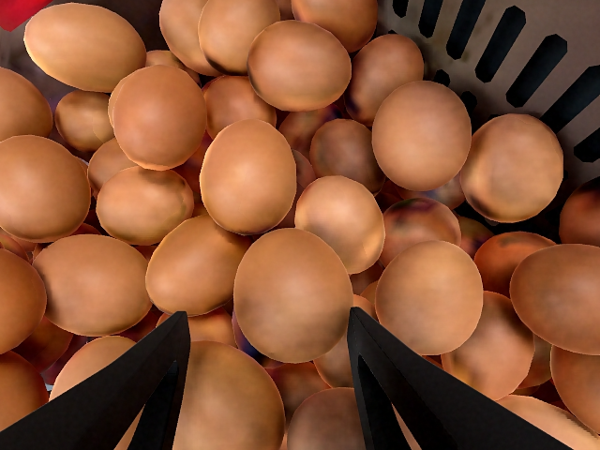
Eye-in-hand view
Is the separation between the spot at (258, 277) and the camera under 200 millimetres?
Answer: Yes.
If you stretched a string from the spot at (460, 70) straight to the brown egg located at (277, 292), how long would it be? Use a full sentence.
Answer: distance from the spot at (460, 70) to the brown egg located at (277, 292) is roughly 144 millimetres
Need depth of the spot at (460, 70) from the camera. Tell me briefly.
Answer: The depth of the spot at (460, 70) is 171 millimetres.
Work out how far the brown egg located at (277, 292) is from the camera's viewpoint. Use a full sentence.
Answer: Judging by eye, the brown egg located at (277, 292) is 107 millimetres from the camera.
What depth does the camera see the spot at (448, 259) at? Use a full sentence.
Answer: The camera is separated from the spot at (448, 259) by 120 millimetres.
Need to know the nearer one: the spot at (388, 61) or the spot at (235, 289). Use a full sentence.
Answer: When the spot at (388, 61) and the spot at (235, 289) are compared by distance to the camera, the closer is the spot at (235, 289).
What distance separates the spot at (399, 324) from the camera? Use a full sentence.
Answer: Looking through the camera, the spot at (399, 324) is about 123 millimetres away.
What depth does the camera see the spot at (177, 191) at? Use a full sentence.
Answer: Seen from the camera, the spot at (177, 191) lies at a depth of 168 millimetres.
